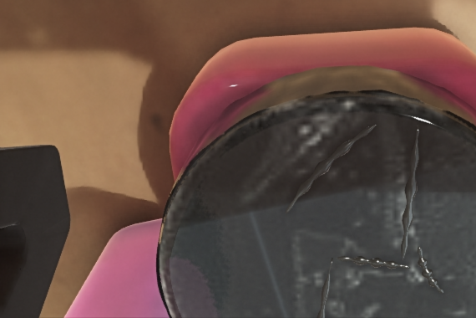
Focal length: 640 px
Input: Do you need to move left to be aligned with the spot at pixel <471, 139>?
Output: No
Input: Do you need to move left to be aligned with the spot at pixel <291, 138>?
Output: Yes
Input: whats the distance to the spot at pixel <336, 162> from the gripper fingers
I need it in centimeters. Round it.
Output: 4
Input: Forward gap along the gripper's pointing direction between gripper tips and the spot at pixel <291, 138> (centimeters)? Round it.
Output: 4
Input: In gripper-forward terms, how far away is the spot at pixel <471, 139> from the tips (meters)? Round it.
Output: 0.04
